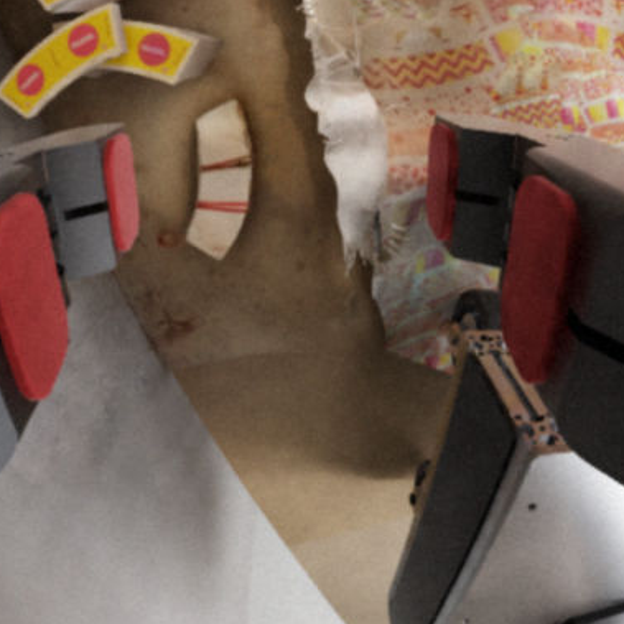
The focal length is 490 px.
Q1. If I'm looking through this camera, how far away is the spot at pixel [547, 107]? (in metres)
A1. Approximately 0.591 m

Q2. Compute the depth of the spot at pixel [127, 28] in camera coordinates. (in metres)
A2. Approximately 0.439 m

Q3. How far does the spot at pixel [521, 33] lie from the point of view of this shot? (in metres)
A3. Approximately 0.547 m

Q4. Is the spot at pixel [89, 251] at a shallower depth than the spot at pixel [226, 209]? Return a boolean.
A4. True

